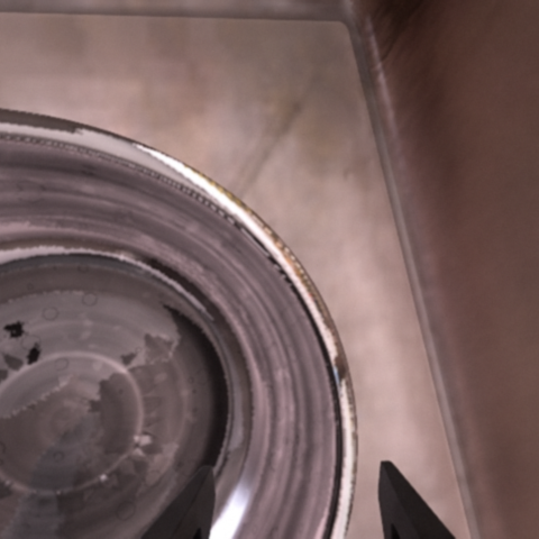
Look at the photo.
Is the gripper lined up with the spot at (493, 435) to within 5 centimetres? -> no
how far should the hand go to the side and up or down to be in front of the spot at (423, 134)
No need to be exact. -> right by 7 centimetres / up by 11 centimetres
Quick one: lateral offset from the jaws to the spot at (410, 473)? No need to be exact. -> right by 7 centimetres
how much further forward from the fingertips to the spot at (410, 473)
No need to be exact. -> ~8 centimetres
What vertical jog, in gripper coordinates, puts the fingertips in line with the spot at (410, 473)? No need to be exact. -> down by 9 centimetres
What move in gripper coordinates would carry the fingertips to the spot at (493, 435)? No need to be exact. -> right by 11 centimetres / down by 6 centimetres / forward by 8 centimetres
